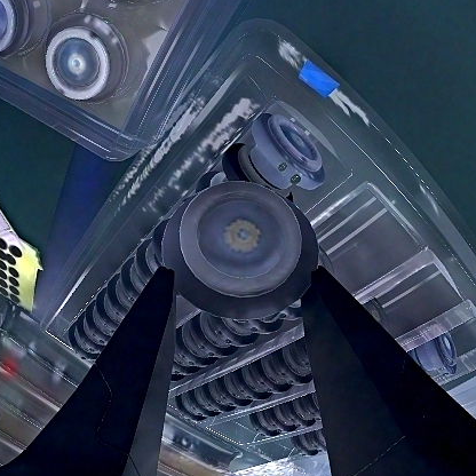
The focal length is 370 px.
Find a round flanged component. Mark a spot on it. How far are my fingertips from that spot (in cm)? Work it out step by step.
Where the fingertips would meet: pixel (235, 280), depth ≈ 9.6 cm
Round flanged component: pixel (253, 264), depth ≈ 8.8 cm
Ahead = object depth - fingertip depth = 8.8 - 9.6 = -0.8 cm
Right of the fingertips ≈ 0.3 cm
Down from the fingertips ≈ -0.5 cm
Straight-line distance = sqrt(ahead^2 + right^2 + down^2) = sqrt((-0.8)^2 + 0.3^2 + (-0.5)^2) = 1.0 cm
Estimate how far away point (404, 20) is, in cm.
12.0
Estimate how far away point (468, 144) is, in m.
0.142
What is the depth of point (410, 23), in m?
0.120
